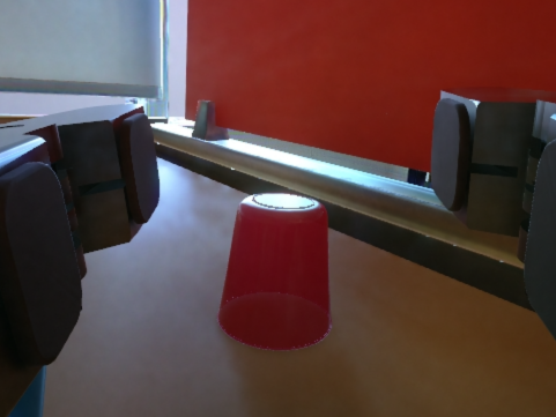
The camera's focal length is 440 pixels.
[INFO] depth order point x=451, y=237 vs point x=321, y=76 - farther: Point x=321, y=76
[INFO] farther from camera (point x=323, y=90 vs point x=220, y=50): Point x=220, y=50
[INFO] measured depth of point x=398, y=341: 28.8 cm
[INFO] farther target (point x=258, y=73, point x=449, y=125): Point x=258, y=73
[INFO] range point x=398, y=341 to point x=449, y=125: 20.1 cm
